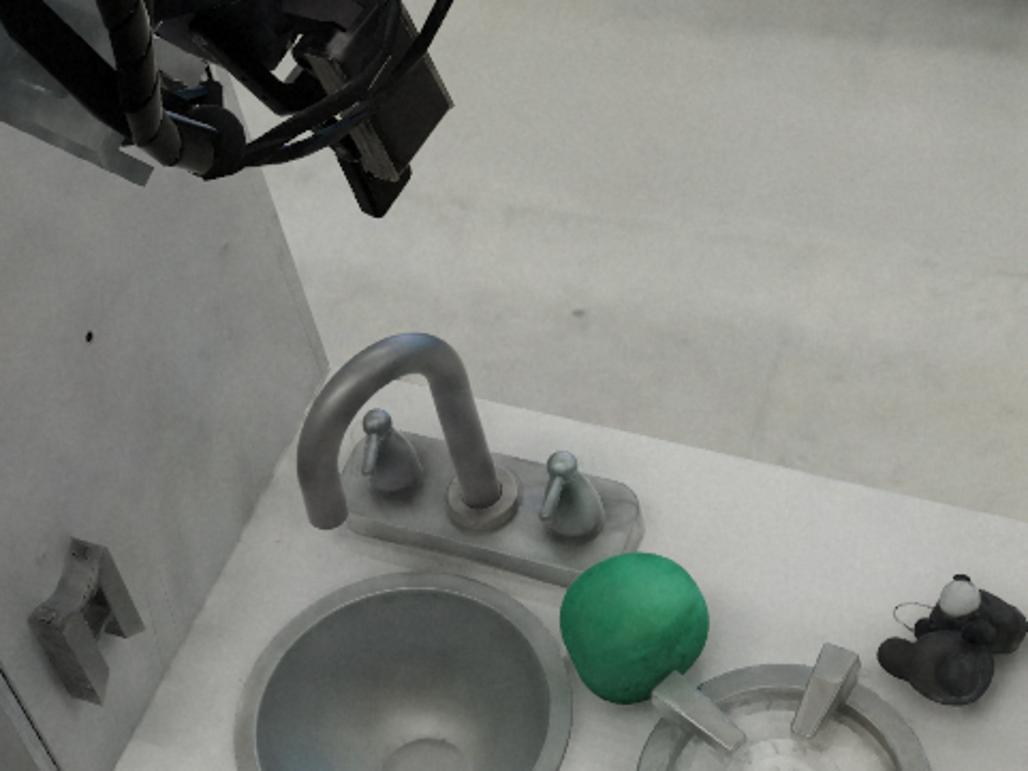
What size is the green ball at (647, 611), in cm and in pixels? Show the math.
Physical span ≈ 7.1 cm
Edges: (572, 668), (694, 577)
Apparent span = √((694 - 572)² + (668 - 577)²) = 152 px
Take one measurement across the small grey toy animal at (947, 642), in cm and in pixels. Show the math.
Physical span ≈ 5.7 cm
Edges: (916, 691), (983, 588)
Apparent span = √((983 - 916)² + (691 - 588)²) = 123 px
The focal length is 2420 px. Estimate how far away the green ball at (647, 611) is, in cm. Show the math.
Depth = focal length × physical span / apparent span = 2420 × 7.1 / 152 = 113.0 cm
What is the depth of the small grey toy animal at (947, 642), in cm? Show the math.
Depth = focal length × physical span / apparent span = 2420 × 5.7 / 123 = 112.1 cm
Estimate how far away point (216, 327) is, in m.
1.210
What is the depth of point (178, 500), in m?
1.203
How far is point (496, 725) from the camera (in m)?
1.207
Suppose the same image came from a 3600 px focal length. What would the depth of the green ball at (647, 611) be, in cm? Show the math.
Depth = focal length × physical span / apparent span = 3600 × 7.1 / 152 = 168.2 cm
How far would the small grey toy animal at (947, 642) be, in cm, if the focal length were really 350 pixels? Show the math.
Depth = focal length × physical span / apparent span = 350 × 5.7 / 123 = 16.2 cm
